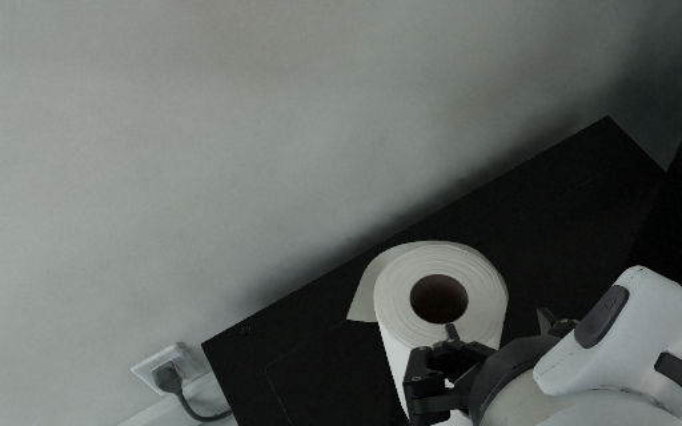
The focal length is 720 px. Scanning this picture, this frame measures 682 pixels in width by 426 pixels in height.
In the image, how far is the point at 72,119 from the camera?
58.9cm

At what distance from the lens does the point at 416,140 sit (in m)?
0.866

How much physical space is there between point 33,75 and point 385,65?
341 mm

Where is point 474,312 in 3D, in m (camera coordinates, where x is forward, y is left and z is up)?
(0.537, -0.100, -0.074)

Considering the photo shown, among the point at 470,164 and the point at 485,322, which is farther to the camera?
the point at 470,164

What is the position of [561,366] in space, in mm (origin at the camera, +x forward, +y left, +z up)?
(296, -91, -63)

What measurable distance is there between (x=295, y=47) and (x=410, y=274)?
9.45 inches

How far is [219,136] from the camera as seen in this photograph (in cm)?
69.1

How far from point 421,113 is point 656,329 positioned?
0.566 metres

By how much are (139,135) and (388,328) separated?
28.3 cm

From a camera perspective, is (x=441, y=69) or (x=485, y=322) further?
(x=441, y=69)

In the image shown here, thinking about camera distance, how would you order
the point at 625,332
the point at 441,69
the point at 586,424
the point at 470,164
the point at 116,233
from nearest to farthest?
the point at 586,424 < the point at 625,332 < the point at 116,233 < the point at 441,69 < the point at 470,164

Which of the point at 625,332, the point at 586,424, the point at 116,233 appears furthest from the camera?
the point at 116,233

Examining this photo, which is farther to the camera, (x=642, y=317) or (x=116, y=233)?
(x=116, y=233)

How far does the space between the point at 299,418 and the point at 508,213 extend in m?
0.355

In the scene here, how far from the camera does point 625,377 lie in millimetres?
285

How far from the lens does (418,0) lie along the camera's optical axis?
687 mm

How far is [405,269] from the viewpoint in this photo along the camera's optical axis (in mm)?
562

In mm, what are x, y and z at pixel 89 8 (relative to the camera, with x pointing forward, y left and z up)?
(523, 183, 149)

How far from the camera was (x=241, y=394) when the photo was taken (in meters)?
0.824

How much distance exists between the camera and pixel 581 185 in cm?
90.0

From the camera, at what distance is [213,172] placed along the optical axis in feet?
2.382

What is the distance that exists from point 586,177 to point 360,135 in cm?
30.9
